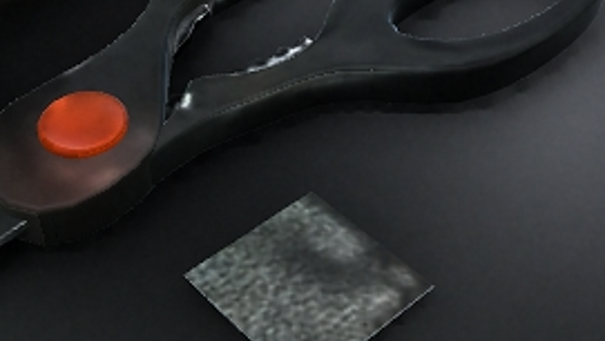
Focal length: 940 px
Comparing how far the spot at [467, 137] and the spot at [280, 277] are from the camera, the farther is the spot at [467, 137].
The estimated depth of the spot at [112, 139] from the camera is 15.1 centimetres.
Seen from the camera, the spot at [119, 148] lies at a depth of 15.2 centimetres.
The camera is separated from the spot at [467, 212] by 16.0 centimetres.
From where the picture was taken, the spot at [41, 281] is about 14.6 centimetres away.
The spot at [313, 197] lies at roughly 15.8 centimetres from the camera.
